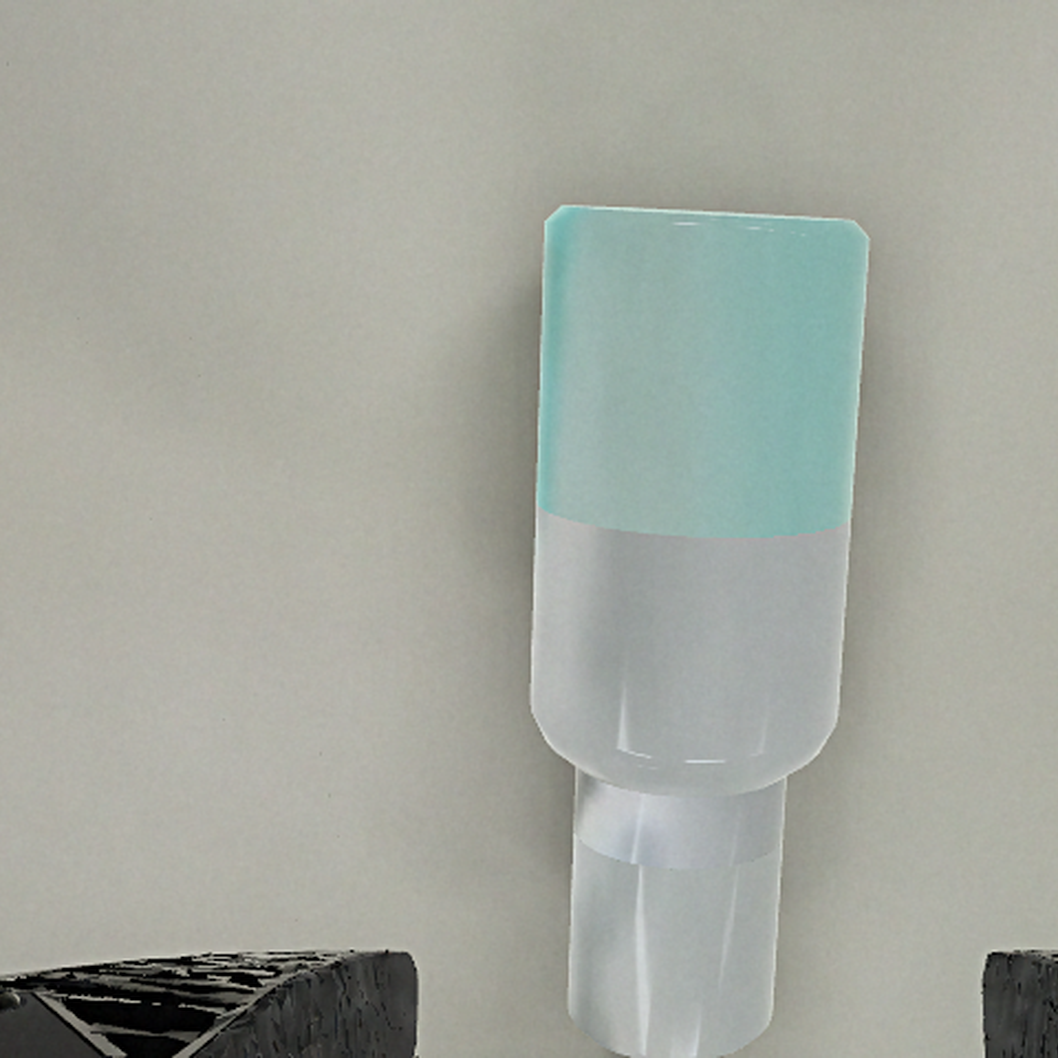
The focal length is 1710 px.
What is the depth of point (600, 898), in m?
0.213
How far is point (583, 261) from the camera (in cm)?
19.4
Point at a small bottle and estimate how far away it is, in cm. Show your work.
Location: (739, 591)
Edges: (678, 868), (707, 212)
Size in the image = sqrt((707 - 678)^2 + (868 - 212)^2) = 657 px
Physical size: about 7.9 cm
Distance from the camera = focal length * physical size / size in the image = 1710 * 7.9 / 657 = 20.6 cm
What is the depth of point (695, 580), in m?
0.195
